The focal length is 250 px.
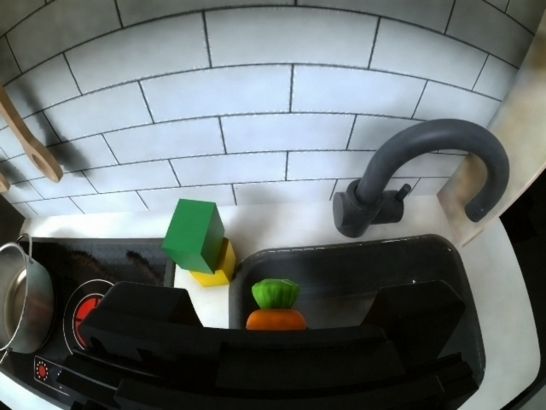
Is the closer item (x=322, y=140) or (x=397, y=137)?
(x=397, y=137)

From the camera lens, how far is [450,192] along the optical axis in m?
0.23

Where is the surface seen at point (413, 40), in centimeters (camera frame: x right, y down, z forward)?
(8.8, -10.3, 11.1)

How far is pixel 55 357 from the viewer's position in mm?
143

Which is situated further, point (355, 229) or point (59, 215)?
point (59, 215)

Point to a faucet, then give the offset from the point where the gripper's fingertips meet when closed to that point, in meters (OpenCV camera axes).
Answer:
[355,213], offset (0.068, -0.076, 0.053)

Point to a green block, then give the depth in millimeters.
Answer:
(206, 231), 145 millimeters

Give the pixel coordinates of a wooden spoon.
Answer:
[52, 168]

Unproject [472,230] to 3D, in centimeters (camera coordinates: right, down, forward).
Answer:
(20.8, 2.6, 19.6)

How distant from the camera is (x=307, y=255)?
0.22 metres

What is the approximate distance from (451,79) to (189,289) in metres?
0.28

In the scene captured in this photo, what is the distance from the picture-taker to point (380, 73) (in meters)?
0.14

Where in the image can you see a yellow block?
[207,280]

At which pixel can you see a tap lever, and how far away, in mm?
[398,199], 201 mm

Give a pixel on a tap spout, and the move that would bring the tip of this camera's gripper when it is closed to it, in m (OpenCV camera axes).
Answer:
(493, 158), offset (0.146, -0.114, -0.030)

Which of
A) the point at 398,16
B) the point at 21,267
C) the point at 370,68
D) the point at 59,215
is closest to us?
the point at 398,16

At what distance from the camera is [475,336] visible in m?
0.16

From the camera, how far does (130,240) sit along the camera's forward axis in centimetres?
22.3

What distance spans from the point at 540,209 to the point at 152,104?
196.0 centimetres

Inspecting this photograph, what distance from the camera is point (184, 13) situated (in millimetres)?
97

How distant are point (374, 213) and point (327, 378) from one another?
18.5 cm

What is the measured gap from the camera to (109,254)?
8.36 inches

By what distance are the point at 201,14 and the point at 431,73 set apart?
15.2cm
